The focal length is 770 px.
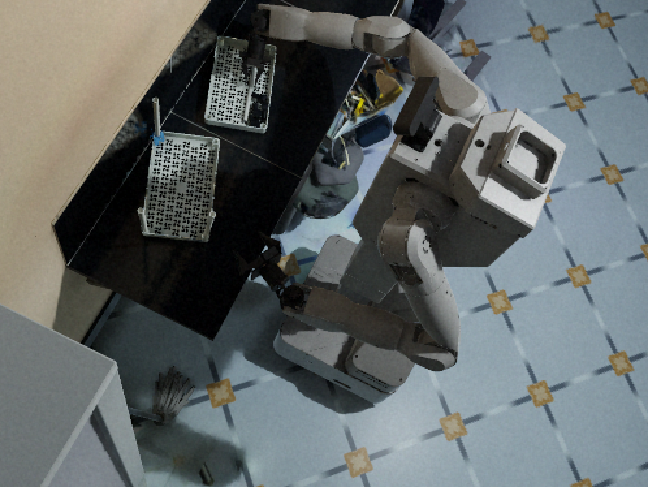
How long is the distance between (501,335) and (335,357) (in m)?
0.843

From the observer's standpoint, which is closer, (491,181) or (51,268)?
(491,181)

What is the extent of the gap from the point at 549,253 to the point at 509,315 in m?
0.385

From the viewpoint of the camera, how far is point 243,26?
8.751 feet

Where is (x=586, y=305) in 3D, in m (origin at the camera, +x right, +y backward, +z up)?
(1.181, -3.455, -0.278)

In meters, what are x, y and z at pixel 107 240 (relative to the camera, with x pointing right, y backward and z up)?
(-0.641, -2.291, 0.010)

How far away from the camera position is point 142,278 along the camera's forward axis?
226.7 cm

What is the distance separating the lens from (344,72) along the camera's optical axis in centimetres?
267.4

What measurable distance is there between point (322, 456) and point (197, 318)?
102.1cm

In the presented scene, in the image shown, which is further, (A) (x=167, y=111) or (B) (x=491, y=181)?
(A) (x=167, y=111)

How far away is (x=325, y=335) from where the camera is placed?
9.581 ft

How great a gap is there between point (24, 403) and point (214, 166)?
5.199ft

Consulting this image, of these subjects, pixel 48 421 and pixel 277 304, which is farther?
pixel 277 304

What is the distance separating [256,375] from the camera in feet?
10.043

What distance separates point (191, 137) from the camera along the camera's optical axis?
2.400 m

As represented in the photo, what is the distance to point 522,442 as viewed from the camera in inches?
124.43

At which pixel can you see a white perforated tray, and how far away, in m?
(240, 86), 2.563 m

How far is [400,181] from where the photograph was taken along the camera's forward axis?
1.909m
